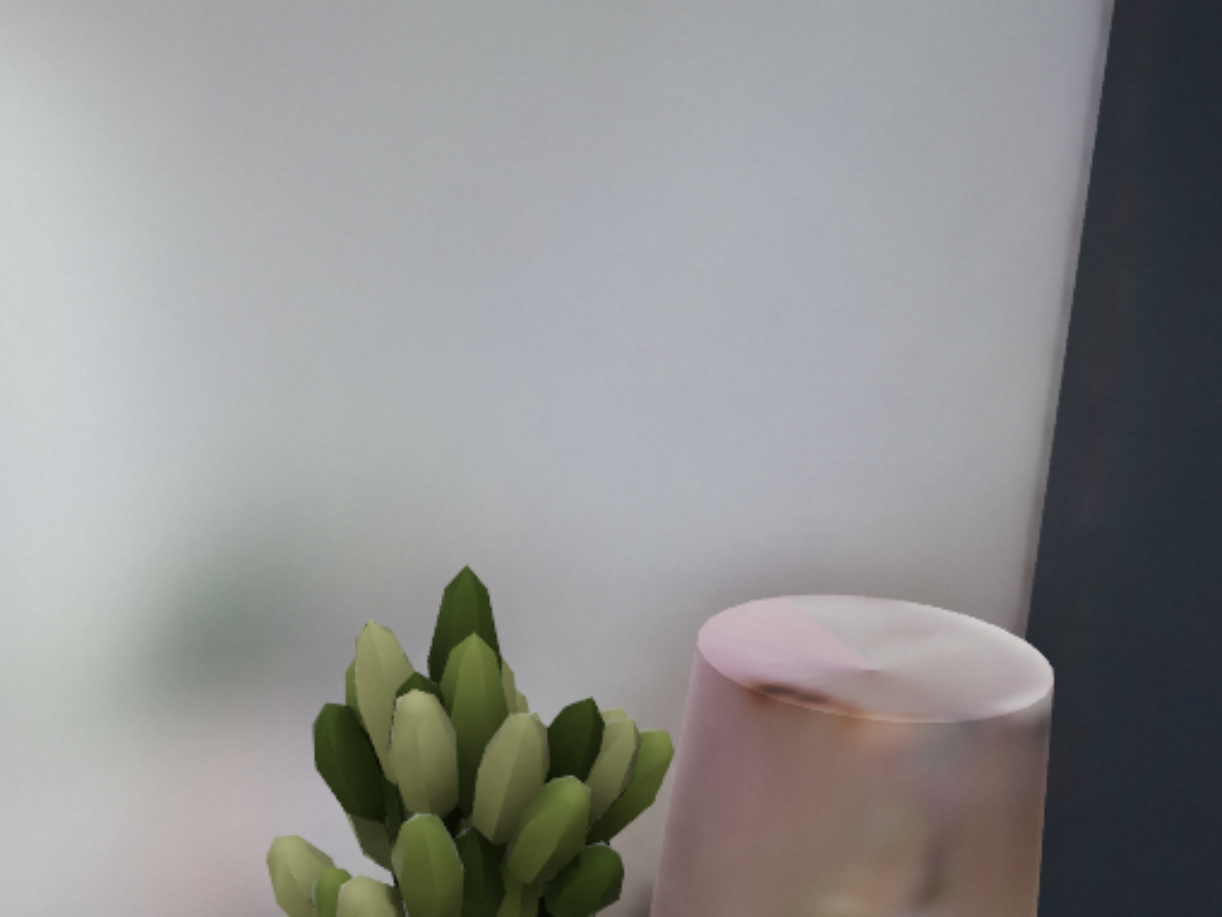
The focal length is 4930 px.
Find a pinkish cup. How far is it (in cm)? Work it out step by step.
Location: (776, 913)
Edges: (669, 803), (1041, 844)
Apparent size = sqrt((1041 - 669)^2 + (844 - 803)^2) = 374 px
Real size ≈ 5.4 cm
Depth = focal length * real size / apparent size = 4930 * 5.4 / 374 = 71.2 cm
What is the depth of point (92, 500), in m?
0.70
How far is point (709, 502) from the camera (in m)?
0.75
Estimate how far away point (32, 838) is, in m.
0.72
